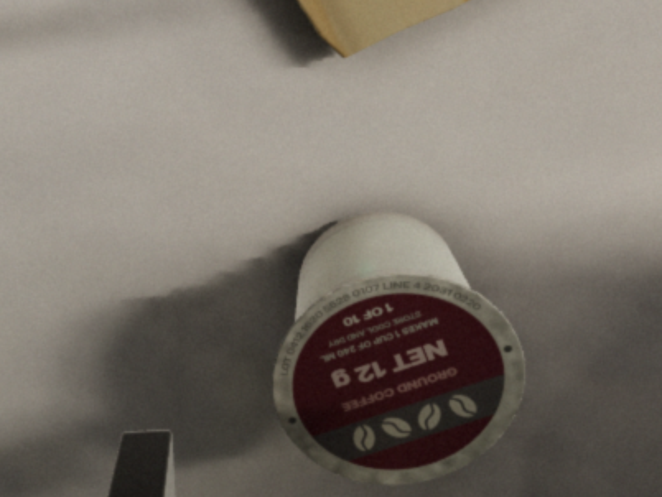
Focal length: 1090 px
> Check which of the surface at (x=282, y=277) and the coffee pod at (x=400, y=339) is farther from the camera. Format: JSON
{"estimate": "surface at (x=282, y=277)"}
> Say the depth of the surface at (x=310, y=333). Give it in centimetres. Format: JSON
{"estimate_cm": 21}
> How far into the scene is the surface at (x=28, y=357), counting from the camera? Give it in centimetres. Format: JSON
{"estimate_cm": 26}
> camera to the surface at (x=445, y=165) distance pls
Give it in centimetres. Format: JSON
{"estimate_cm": 25}
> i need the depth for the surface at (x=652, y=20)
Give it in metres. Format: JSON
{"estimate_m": 0.24}
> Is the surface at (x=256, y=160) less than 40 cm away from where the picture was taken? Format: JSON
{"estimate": true}
